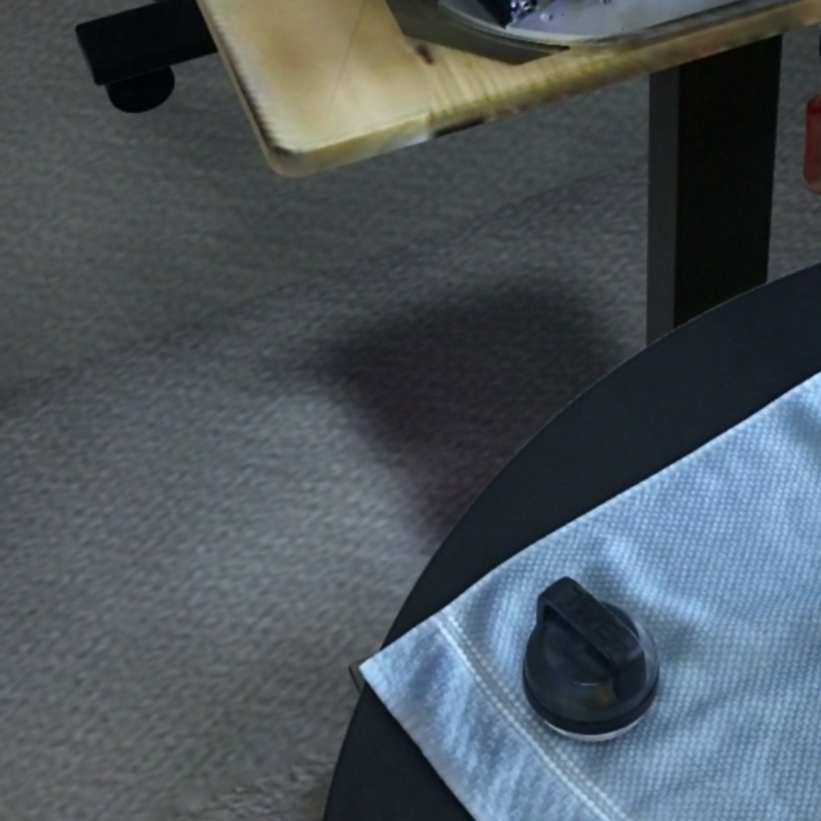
Input: 0.04 m wide hole, the black lid at pixel x=600, y=655 pass or not
Output: nope
Input: How far does the camera sit from the black lid at pixel x=600, y=655?
Output: The image puts the black lid at pixel x=600, y=655 at a depth of 1.6 m.
